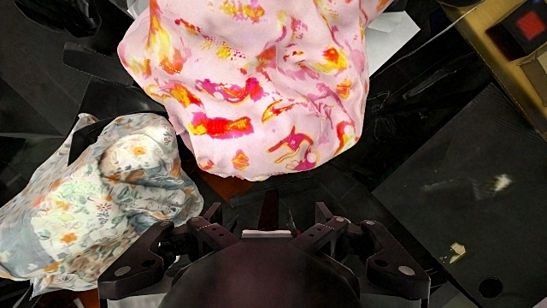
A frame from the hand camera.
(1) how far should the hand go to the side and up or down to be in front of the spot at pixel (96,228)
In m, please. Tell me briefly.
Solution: 0.298 m left and 0.088 m down, then it's aligned.
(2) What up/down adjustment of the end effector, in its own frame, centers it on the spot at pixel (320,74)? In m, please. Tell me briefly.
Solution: 0.162 m up.
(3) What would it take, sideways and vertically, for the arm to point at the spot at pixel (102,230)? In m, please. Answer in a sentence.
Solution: The offset is 0.293 m left and 0.095 m down.
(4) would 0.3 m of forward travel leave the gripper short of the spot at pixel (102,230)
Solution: no
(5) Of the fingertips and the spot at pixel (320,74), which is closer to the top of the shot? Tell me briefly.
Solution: The spot at pixel (320,74) is nearer the top of the shot than the fingertips.
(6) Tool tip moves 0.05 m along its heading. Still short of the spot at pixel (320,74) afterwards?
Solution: yes
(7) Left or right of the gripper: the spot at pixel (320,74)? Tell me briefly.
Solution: Right, I think.
